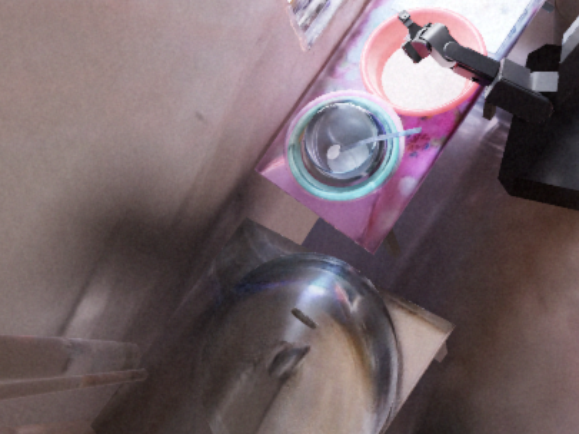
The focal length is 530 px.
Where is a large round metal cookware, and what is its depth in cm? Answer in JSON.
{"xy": [262, 374], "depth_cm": 137.3}
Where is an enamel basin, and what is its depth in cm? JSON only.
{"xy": [392, 115], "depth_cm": 152.2}
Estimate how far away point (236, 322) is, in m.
1.503
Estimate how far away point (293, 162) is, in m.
1.515
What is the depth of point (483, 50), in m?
1.540
